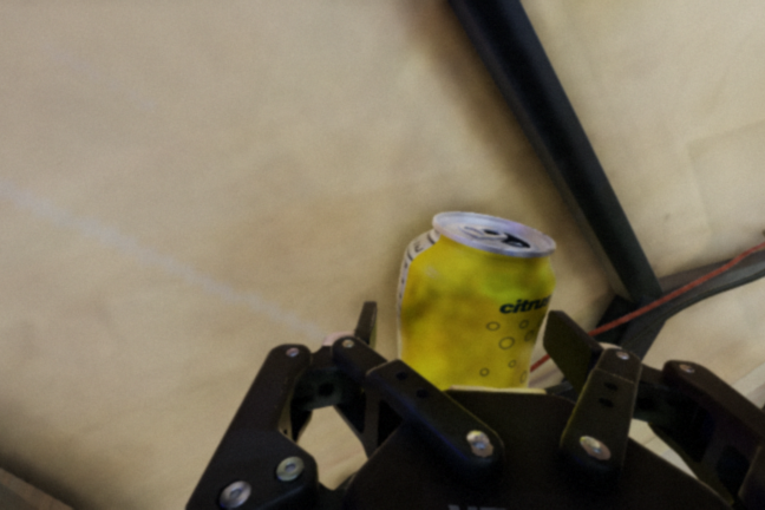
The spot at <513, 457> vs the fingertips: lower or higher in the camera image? Lower.
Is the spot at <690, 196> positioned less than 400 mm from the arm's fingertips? Yes.
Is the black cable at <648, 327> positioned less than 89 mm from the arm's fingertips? No.
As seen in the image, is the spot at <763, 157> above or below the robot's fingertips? Above.
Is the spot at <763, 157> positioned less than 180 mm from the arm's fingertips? No.
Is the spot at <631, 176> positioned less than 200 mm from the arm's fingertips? Yes.
